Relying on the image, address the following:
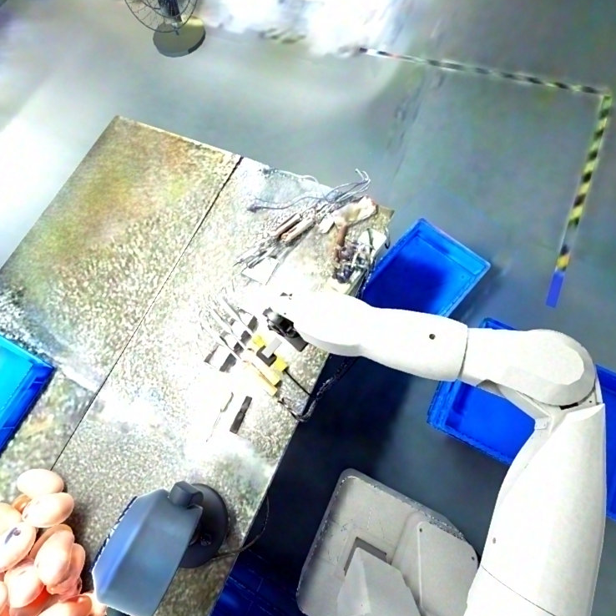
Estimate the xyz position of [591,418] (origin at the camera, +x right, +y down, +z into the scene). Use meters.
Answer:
(0.374, 0.146, 0.434)

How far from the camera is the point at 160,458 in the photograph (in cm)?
90.1

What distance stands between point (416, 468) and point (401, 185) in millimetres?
1528

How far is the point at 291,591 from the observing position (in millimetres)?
1291

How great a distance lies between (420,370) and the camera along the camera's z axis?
523 millimetres

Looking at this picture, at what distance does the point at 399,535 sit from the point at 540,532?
1024mm

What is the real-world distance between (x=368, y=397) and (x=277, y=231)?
3.204 feet

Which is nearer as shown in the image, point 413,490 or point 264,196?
point 264,196

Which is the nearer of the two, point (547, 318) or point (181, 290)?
point (181, 290)

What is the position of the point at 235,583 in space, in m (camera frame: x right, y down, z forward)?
(-0.262, 1.000, 1.178)

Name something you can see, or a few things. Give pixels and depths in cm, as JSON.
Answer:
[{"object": "metal soldering iron rack", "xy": [218, 359], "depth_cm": 96.7}]

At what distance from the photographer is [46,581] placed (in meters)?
0.71

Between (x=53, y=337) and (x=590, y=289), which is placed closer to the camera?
(x=53, y=337)

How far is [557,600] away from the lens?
364 millimetres

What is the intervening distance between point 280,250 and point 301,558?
1.35 meters

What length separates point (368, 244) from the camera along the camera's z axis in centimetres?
95.2

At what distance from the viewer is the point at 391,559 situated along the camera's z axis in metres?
1.21

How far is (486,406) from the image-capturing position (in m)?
1.19
